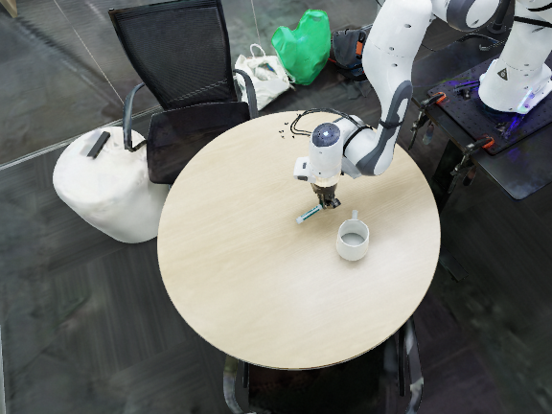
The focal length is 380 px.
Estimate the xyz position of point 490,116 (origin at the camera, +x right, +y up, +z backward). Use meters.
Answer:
(0.669, 0.283, -1.160)

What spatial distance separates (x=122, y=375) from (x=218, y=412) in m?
0.492

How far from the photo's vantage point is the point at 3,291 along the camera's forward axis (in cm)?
208.4

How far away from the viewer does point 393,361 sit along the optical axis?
1263 millimetres

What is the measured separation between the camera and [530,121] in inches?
44.59

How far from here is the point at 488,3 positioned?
679 mm

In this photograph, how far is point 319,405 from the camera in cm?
122.8

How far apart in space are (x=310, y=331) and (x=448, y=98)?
85.3 cm

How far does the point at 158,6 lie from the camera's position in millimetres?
1569

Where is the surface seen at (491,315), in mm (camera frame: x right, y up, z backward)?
(989, -500, -1708)

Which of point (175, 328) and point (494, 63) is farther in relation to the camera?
point (175, 328)

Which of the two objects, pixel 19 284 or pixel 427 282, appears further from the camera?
pixel 19 284

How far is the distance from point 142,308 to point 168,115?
0.962 metres

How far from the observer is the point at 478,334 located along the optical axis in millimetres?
1678

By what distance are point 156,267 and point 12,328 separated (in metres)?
0.746

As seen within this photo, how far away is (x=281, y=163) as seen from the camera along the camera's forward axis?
1.364 meters

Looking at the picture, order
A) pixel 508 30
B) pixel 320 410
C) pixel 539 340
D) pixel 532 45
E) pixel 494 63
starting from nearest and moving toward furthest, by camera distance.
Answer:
1. pixel 532 45
2. pixel 494 63
3. pixel 320 410
4. pixel 508 30
5. pixel 539 340
